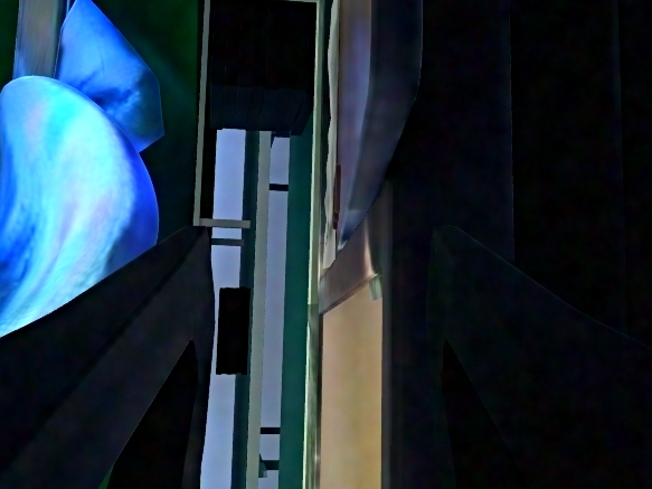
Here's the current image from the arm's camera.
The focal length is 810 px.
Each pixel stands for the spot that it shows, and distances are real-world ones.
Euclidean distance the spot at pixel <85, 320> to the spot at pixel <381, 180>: 11.6 cm.
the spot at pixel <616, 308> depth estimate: 16.6 cm.
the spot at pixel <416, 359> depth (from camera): 15.9 cm.
